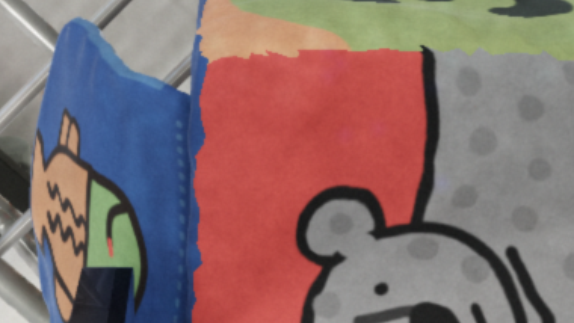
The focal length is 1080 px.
Measured in 3D, the distance from the spot at [260, 299] to the spot at [246, 162] is 0.02 metres.
Relative to the camera, the spot at [348, 92] sits at a depth of 0.14 metres.
Straight-line distance, the spot at [524, 201] to the spot at [538, 129]: 0.01 metres.
From where the picture was taken, the spot at [246, 162] is about 0.14 metres away.
